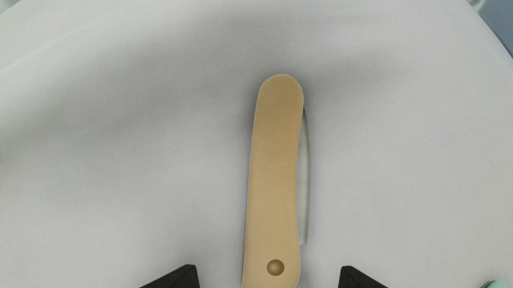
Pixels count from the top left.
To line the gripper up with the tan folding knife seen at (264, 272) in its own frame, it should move 0.1 inches left and 0.5 inches down.
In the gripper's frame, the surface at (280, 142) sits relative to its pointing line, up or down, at 1.3 inches up.
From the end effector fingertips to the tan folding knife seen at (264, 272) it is 1.0 inches.
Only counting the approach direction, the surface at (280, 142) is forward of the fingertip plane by 2.0 inches.
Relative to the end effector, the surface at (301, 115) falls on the right.
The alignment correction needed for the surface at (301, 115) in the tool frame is 0.6 inches right and 1.7 inches up.
